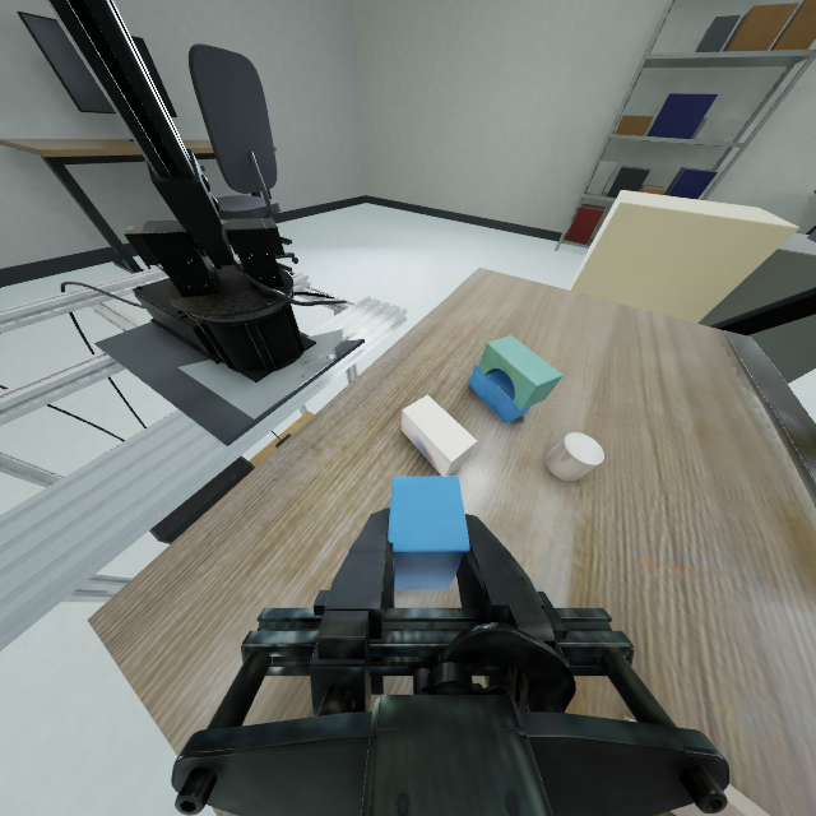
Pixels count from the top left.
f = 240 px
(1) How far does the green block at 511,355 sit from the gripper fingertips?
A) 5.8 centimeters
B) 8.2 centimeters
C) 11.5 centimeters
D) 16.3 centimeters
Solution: D)
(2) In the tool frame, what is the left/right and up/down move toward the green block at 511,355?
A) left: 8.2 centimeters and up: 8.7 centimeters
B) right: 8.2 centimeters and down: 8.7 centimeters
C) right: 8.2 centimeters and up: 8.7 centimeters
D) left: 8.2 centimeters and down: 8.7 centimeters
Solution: C)
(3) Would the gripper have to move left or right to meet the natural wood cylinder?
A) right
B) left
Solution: A)
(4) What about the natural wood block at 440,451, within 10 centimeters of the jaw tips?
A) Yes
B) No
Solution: A)
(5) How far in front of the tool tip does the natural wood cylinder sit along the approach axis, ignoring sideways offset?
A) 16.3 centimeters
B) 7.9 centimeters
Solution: B)
